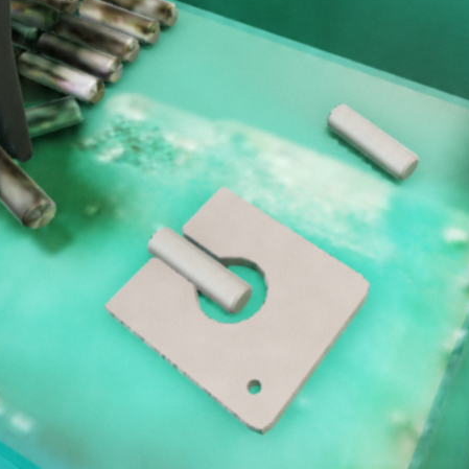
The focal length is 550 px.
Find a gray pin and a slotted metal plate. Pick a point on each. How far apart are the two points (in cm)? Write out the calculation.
Gray pin: at (234, 291), depth ~ 14.7 cm
Slotted metal plate: at (283, 322), depth ~ 14.6 cm
Gap across the image ~ 1.5 cm
Depth gap = 14.7 - 14.6 = 0.1 cm
Distance = sqrt(gap across the image**2 + depth gap**2) = sqrt(1.5**2 + 0.1**2) = 1.5 cm
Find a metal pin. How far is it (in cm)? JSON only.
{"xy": [62, 114], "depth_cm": 18.4}
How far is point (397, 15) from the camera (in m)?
0.180
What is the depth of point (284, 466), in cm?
13.4
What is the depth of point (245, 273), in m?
0.161
